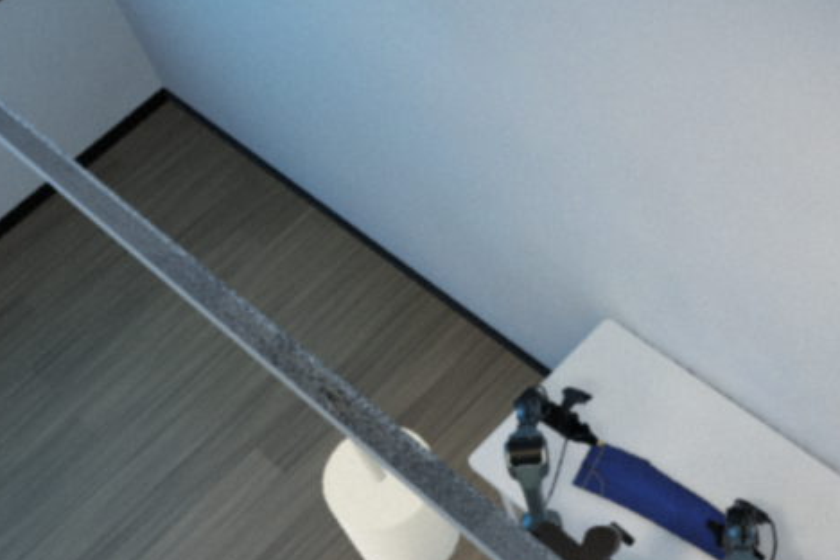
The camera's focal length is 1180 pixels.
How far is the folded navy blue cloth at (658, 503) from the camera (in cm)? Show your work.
Real span ≈ 12.6 cm
Opposite edges: (650, 520), (671, 479)
Span in the image = √((671 - 650)² + (520 - 479)²) = 46 px
Distance from the camera = focal length · real span / span in the image = 1180 · 12.6 / 46 = 323.2 cm
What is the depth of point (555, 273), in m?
3.462
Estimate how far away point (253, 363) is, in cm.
442.9
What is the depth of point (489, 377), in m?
4.218
